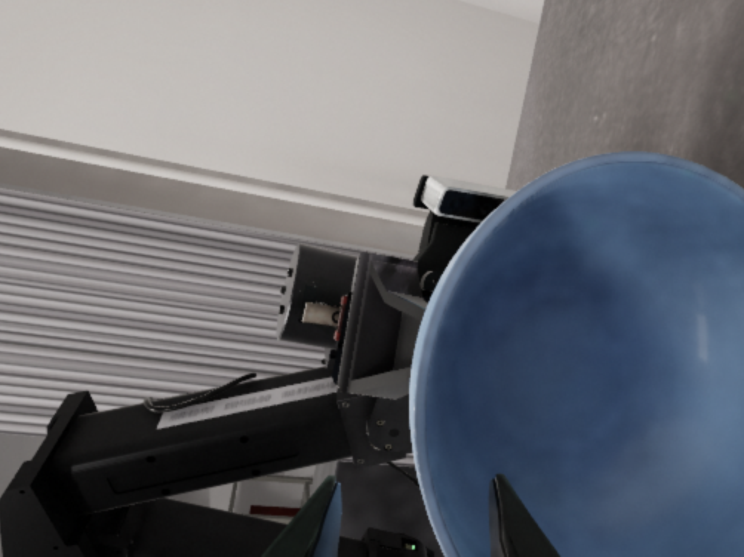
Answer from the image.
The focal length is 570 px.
In the wrist-mounted camera's picture, how far above or below the tool's aim does pixel (504, 225) appear?
(1) up by 3.4 centimeters (2) down by 3.4 centimeters
Answer:
1
What's the straight-line gap from fingertip to pixel (719, 267)?
(1) 13.1 centimeters (2) 7.3 centimeters
Answer:
1
Quick check: fingertips to pixel (504, 225), along the approach axis, how far?
(1) 1.8 centimeters (2) 7.0 centimeters (3) 3.6 centimeters
Answer:
2
gripper has to go left to reach pixel (131, 483)?
(1) Yes (2) No
Answer:
1
Which way should I jog the tool to line it up with pixel (504, 225), left or right?
(1) right (2) left
Answer:
1
How much approach distance remains between the fingertips and pixel (131, 483)?
(1) 44.2 centimeters (2) 21.0 centimeters
Answer:
2
